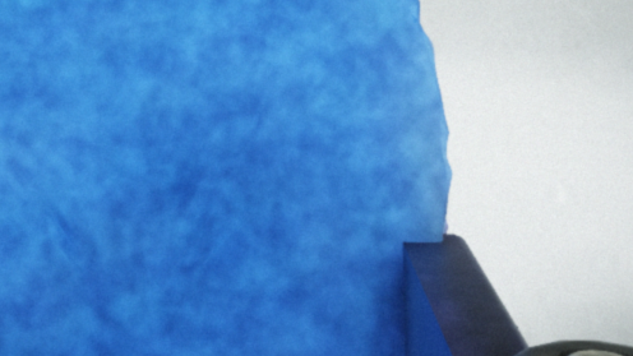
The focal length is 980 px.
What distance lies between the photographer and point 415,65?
100 mm

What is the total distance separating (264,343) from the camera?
0.094m

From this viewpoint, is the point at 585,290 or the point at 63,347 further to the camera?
the point at 585,290

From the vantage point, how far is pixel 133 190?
0.316 feet

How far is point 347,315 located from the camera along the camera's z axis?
9.5 cm

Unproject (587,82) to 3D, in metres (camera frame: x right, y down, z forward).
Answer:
(0.070, -0.025, 0.255)

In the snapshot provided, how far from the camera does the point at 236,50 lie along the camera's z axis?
0.100 metres

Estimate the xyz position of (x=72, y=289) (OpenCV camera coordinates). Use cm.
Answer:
(-2.4, 1.1, 9.4)

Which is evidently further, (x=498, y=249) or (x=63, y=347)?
(x=498, y=249)

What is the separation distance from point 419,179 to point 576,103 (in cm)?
16.8

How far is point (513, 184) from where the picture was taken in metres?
0.254

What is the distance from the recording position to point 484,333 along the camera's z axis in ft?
0.240

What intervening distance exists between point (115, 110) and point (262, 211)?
18 mm

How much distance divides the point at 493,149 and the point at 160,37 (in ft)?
0.545

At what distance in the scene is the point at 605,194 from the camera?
9.98 inches

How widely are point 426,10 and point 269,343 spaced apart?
17.4cm

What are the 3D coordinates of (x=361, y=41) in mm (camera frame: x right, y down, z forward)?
(5, -14, 100)

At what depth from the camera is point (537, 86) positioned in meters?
0.255

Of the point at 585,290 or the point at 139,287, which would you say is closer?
the point at 139,287

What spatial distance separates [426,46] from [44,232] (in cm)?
4.3

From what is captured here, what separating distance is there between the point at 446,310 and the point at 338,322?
0.019 meters
